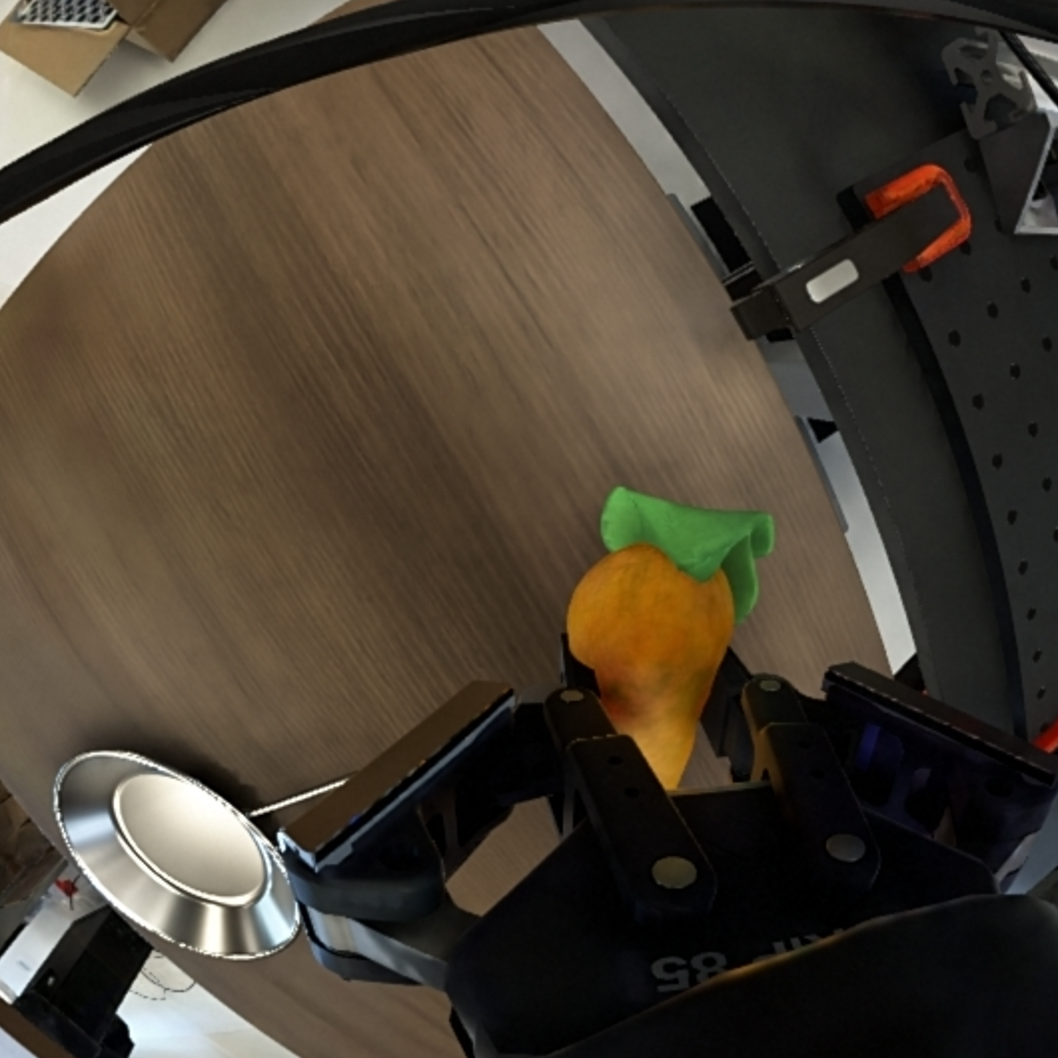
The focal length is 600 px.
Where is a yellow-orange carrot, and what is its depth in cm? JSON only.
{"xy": [689, 569], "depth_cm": 12.9}
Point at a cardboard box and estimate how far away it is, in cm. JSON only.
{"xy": [164, 6], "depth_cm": 62.0}
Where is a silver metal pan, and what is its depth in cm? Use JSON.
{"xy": [128, 833], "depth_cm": 24.4}
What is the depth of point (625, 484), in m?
0.193
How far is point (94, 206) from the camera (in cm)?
17.6
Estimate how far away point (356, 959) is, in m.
0.073
